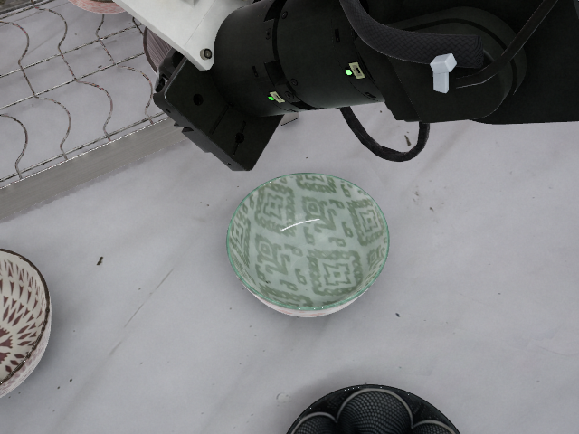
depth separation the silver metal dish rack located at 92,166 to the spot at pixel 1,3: 24 centimeters.
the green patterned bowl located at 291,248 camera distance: 49 centimeters.
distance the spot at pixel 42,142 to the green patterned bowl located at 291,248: 26 centimeters.
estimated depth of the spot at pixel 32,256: 51 centimeters.
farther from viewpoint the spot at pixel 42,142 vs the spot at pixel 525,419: The spot at pixel 42,142.
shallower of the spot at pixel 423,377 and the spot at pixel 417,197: The spot at pixel 423,377.
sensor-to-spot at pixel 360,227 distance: 48 centimeters.
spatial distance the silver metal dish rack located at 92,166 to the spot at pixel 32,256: 9 centimeters.
